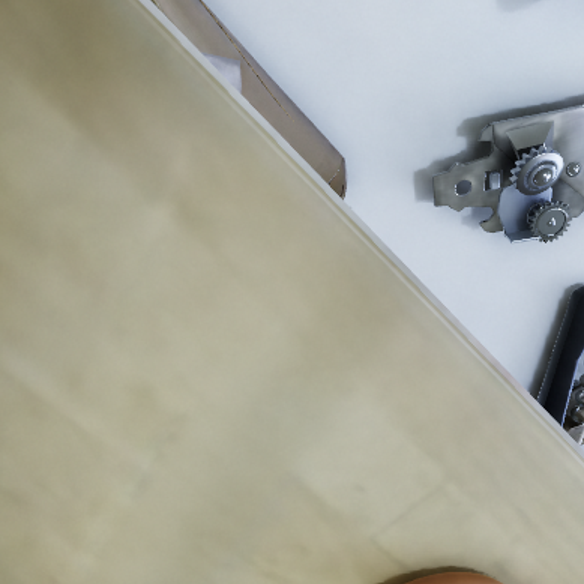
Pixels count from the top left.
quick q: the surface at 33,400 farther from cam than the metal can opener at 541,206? No.
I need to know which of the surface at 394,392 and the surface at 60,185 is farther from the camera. surface at 394,392
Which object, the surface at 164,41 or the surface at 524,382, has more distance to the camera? surface at 524,382
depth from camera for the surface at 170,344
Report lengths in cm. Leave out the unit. 15.5
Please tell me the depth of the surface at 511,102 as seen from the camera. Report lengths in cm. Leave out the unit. 34.0
